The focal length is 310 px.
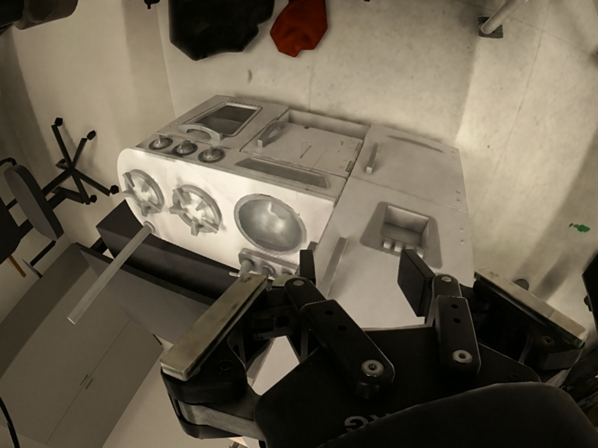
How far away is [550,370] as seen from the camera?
71 mm

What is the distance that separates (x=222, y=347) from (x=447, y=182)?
65.5cm

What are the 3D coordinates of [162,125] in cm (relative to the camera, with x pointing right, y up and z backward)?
(-58.7, 42.2, -118.6)

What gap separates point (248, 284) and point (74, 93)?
70.70 inches

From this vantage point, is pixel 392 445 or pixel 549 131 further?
pixel 549 131

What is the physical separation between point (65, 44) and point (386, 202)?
1.676m

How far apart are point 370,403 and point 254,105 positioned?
2.913 feet

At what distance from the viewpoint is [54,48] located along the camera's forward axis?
3.559 feet

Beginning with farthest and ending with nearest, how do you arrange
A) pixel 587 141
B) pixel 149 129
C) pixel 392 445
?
pixel 149 129, pixel 587 141, pixel 392 445

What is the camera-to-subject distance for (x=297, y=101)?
0.925 metres

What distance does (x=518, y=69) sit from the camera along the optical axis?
1.988 ft

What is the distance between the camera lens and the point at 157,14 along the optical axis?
85.0cm

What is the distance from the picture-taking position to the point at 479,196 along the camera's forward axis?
892 millimetres

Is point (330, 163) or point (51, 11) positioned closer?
point (51, 11)

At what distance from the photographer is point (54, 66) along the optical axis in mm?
1166

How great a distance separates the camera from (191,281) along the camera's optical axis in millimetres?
923

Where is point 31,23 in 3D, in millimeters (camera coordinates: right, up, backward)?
(-165, 124, -109)
